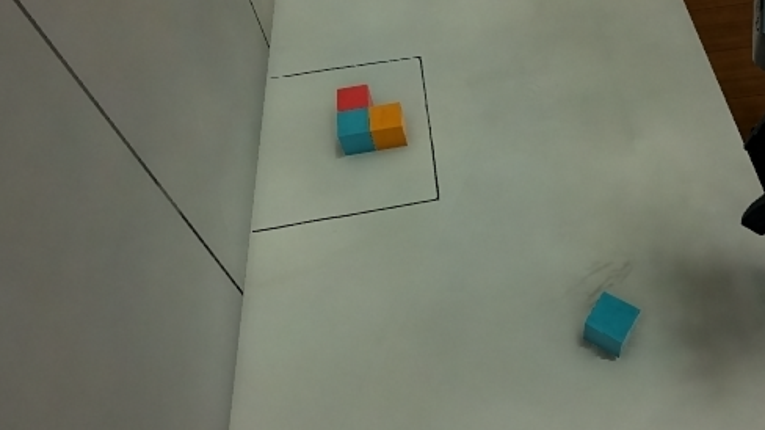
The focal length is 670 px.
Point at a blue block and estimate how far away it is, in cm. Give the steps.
Location: (612, 320)
Edge pixels: (598, 346), (623, 301)
Apparent size = √((623 − 598)² + (346 − 301)²) = 51 px
Actual size ≈ 5.3 cm
Distance from the camera = focal length × actual size ÷ apparent size = 670 × 5.3 ÷ 51 = 69.6 cm
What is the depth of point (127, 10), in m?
0.557
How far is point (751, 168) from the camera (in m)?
0.781
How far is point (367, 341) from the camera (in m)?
0.707
